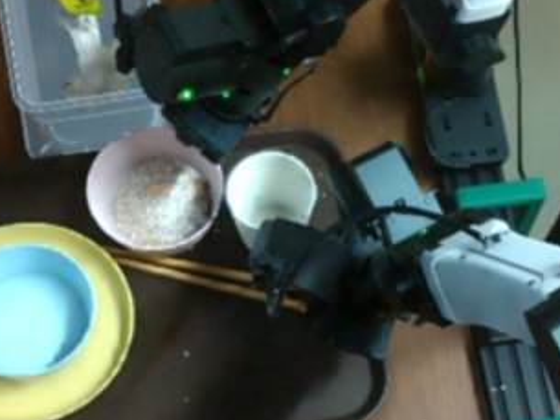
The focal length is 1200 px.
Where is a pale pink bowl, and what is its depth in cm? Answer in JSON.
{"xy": [129, 158], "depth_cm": 110.6}
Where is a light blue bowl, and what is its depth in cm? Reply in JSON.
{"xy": [10, 334], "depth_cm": 105.1}
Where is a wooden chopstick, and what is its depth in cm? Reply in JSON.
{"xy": [250, 294], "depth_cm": 108.5}
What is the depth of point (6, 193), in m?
1.102
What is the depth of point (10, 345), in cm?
104.8
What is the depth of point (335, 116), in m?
1.169
